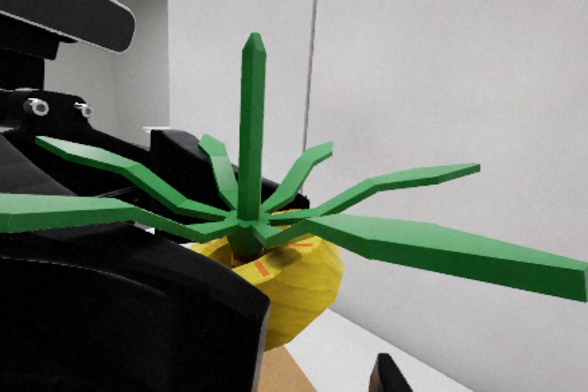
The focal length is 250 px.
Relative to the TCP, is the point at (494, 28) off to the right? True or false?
True

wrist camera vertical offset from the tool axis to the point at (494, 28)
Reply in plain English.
In the wrist view, the vertical jog that puts the tool tip in line with the point at (494, 28) is 146 millimetres up.

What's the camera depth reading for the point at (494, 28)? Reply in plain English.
The point at (494, 28) sits 238 millimetres from the camera.

